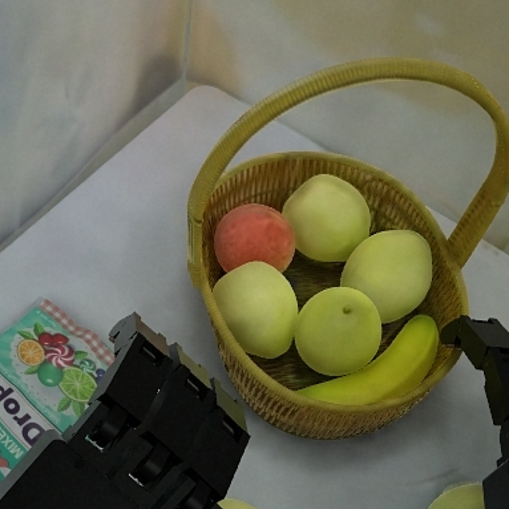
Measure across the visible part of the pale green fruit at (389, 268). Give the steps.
Actual size ≈ 7.2 cm
Opposite edges: (360, 243), (423, 298)
Size in the image = sqrt((423 - 360)^2 + (298 - 243)^2) = 84 px
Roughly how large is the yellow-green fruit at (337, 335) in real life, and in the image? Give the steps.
Actual size ≈ 7.4 cm
Opposite edges: (337, 287), (337, 376)
Size in the image = 376 - 287 = 89 px
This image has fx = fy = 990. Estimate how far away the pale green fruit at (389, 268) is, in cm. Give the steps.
Distance = focal length * actual size / size in the image = 990 * 7.2 / 84 = 84.9 cm
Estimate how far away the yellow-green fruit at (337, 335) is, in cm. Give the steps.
Distance = focal length * actual size / size in the image = 990 * 7.4 / 89 = 82.3 cm
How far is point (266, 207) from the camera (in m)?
0.88
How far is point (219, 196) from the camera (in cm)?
89.1
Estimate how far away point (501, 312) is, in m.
0.90
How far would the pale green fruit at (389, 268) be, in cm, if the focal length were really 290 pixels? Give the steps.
Distance = focal length * actual size / size in the image = 290 * 7.2 / 84 = 24.9 cm
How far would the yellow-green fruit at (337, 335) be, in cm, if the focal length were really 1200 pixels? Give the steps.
Distance = focal length * actual size / size in the image = 1200 * 7.4 / 89 = 99.8 cm
